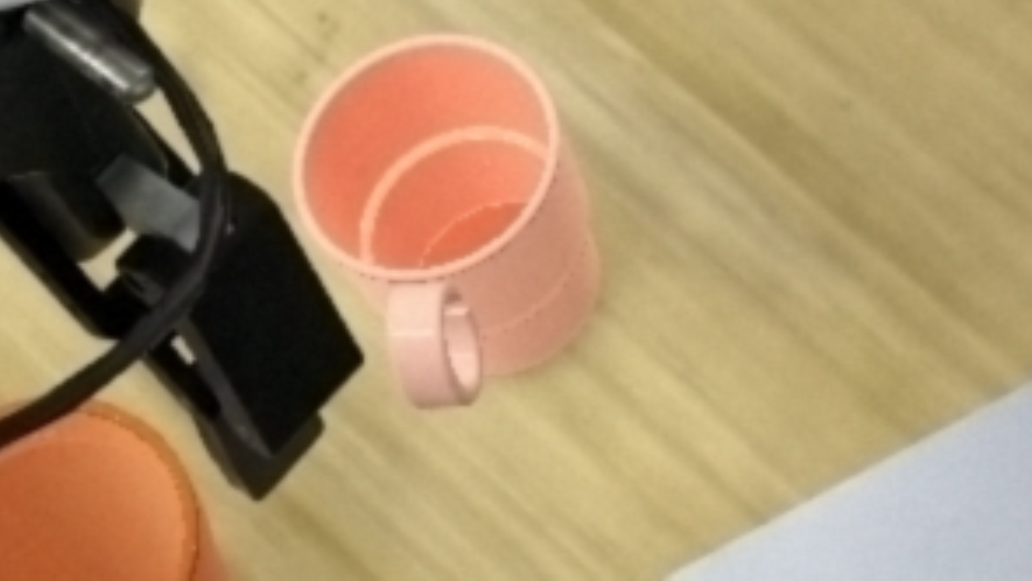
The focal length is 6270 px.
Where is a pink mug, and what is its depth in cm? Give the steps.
Location: (512, 267)
Endpoints: (367, 56), (545, 360)
Size in pixels = √((545 - 367)² + (360 - 56)²) = 352 px
Actual size ≈ 8.3 cm
Depth = focal length × actual size / size in pixels = 6270 × 8.3 / 352 = 147.8 cm
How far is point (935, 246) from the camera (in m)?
1.424
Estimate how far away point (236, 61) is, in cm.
150.8
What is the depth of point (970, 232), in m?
1.423
